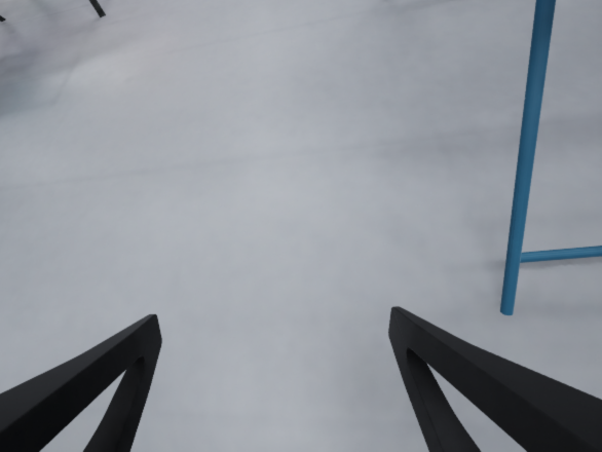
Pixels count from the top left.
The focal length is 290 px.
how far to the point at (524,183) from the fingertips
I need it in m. 0.32
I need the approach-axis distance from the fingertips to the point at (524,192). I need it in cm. 19
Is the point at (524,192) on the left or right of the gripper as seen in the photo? right
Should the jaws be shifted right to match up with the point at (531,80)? yes
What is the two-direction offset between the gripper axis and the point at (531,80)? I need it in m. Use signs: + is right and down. (0.24, -0.10)
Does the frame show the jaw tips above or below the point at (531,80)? below
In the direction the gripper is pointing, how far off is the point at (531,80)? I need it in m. 0.20
